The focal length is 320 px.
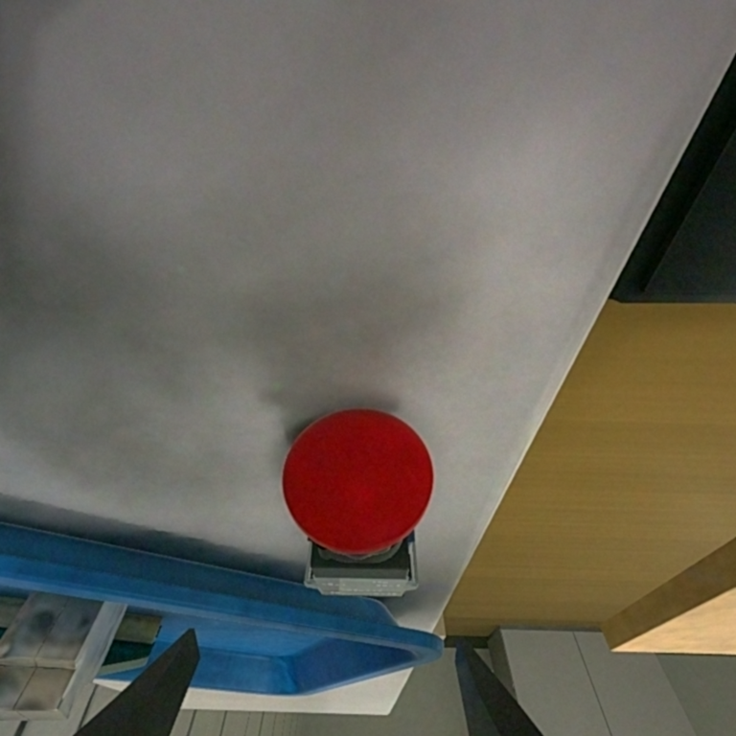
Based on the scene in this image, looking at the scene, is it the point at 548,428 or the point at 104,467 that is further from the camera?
the point at 548,428

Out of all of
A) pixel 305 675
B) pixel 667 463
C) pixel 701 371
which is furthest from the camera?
pixel 667 463

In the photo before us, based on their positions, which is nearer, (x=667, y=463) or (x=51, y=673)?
(x=51, y=673)

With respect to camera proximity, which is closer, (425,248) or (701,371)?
(425,248)

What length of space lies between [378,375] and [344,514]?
3.6 cm

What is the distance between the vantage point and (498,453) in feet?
0.367

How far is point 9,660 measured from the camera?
0.420ft

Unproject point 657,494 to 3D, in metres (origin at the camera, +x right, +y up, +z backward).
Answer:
(1.286, -0.563, -1.439)

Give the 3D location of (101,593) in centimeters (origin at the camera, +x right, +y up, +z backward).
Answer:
(-10.8, -9.1, -13.1)

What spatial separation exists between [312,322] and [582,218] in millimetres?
61

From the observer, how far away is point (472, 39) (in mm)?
48

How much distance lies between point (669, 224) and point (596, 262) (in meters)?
0.627

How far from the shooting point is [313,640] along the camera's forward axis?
0.277 meters

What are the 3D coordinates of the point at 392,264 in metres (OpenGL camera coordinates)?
(0.005, 0.023, -0.070)

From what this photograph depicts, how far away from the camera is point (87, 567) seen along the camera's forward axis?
0.147 m

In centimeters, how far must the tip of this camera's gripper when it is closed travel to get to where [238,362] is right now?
7.7

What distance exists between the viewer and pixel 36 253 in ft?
0.231

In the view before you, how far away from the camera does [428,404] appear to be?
0.097 m

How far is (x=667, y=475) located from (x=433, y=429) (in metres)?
1.792

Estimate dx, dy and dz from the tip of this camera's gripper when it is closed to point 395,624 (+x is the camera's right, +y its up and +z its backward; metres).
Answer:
(0.027, -0.084, -0.112)

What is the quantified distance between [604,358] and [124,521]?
116.5 centimetres

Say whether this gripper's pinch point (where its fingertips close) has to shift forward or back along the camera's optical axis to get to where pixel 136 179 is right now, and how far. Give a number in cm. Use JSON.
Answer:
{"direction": "back", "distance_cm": 2.4}

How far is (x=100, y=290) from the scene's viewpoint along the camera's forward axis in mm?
76

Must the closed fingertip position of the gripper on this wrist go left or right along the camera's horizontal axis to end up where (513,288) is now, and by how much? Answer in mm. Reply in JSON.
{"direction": "right", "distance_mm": 44}

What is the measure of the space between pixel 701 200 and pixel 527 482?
1.206 m

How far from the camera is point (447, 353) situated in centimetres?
8.5

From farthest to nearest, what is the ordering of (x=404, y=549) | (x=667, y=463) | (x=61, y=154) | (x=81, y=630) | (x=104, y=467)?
(x=667, y=463) → (x=81, y=630) → (x=104, y=467) → (x=404, y=549) → (x=61, y=154)
